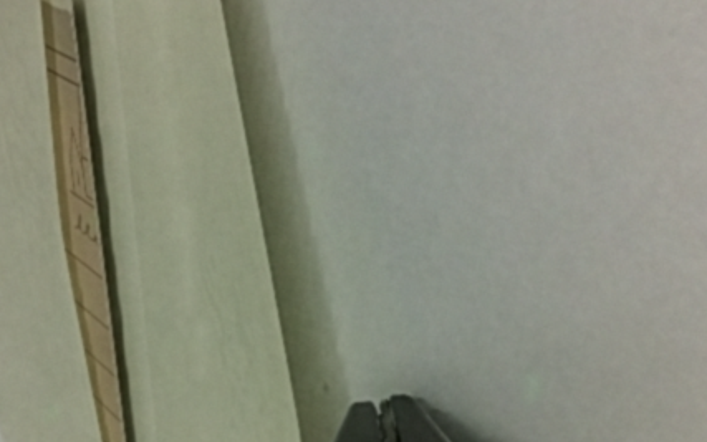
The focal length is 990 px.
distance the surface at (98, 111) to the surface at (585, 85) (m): 0.110
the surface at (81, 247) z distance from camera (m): 0.202
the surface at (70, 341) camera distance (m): 0.218
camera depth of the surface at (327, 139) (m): 0.135
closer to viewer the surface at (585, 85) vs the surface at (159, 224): surface at (585, 85)
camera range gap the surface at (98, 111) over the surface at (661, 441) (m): 0.081
